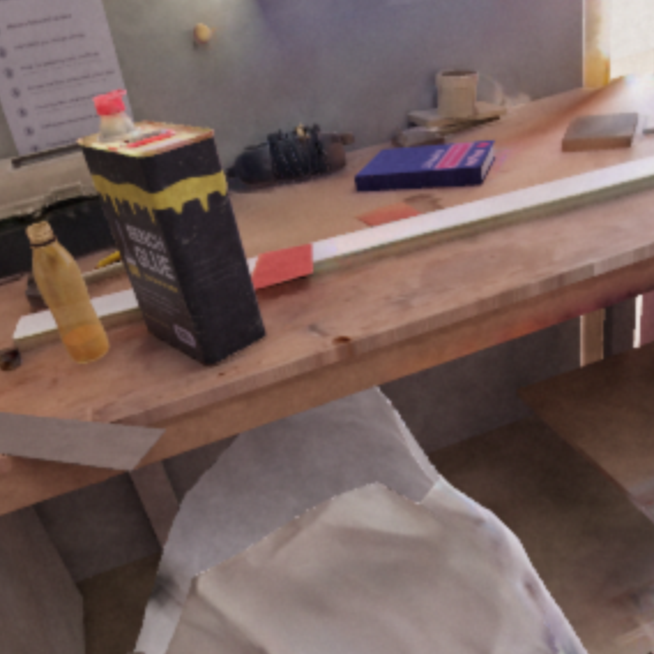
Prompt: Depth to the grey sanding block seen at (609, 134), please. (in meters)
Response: 1.22 metres

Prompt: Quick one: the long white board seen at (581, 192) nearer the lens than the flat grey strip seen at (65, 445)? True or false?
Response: false

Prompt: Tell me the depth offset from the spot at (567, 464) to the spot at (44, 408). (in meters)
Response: -0.94 metres

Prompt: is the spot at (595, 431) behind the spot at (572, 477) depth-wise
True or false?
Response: false

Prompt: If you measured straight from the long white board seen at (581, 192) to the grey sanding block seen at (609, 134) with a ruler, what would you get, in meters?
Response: 0.26 metres

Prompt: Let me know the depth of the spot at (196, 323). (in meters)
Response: 0.81 metres

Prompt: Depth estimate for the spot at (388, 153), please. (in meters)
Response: 1.34 metres

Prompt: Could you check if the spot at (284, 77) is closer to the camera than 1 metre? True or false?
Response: false

